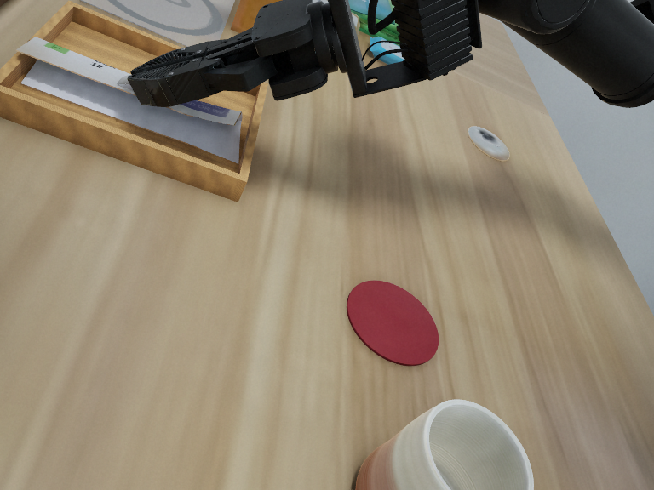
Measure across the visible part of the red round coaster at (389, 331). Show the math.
True span ≈ 8.9 cm
Opposite edges: (355, 286), (429, 359)
Span in pixels = √((429 − 355)² + (359 − 286)²) = 104 px
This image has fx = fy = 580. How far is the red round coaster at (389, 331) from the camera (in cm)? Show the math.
Depth = focal length × true span ÷ span in pixels = 580 × 8.9 ÷ 104 = 49.6 cm
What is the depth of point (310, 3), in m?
0.468
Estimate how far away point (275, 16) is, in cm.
47.3
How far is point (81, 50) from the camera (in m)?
0.580
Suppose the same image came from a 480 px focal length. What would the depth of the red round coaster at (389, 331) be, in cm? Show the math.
Depth = focal length × true span ÷ span in pixels = 480 × 8.9 ÷ 104 = 41.1 cm
